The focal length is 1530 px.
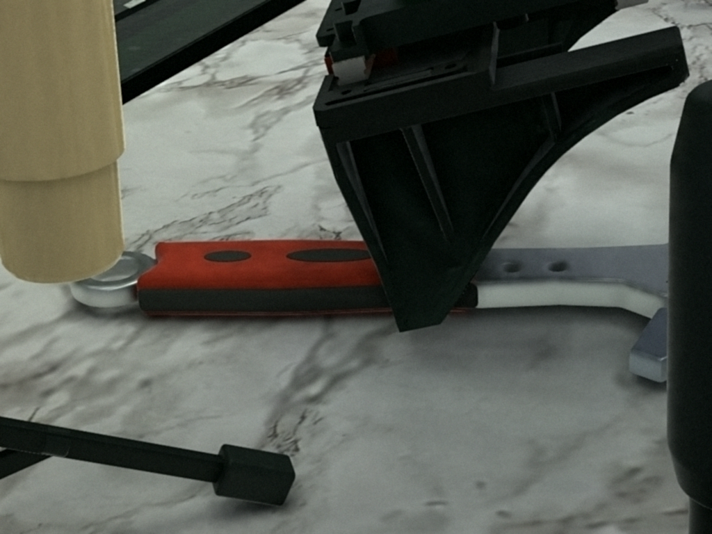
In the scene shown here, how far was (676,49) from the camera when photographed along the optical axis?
1.304 ft

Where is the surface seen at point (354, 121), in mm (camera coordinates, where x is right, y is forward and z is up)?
(0, 415, 40)

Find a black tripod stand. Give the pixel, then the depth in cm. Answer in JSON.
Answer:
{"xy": [43, 442], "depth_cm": 37.1}

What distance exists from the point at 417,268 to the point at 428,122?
4.7 cm

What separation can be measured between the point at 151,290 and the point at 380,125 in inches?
4.48

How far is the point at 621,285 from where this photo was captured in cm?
47.1

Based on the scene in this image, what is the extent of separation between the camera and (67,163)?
0.953 feet

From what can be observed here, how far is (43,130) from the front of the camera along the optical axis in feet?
0.940

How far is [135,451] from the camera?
379mm

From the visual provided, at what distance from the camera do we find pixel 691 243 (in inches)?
8.16

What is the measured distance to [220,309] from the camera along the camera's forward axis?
1.602 feet

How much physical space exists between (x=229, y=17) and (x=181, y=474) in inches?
18.61

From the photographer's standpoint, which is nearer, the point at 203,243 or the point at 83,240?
the point at 83,240

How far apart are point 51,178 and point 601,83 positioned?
0.183 m

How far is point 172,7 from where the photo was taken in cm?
84.2

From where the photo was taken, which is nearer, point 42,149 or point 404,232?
point 42,149

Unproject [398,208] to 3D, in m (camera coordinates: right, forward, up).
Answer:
(0.012, 0.445, 0.017)

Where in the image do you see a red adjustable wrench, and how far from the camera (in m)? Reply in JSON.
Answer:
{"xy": [224, 276], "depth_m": 0.487}

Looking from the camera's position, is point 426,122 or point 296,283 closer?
point 426,122
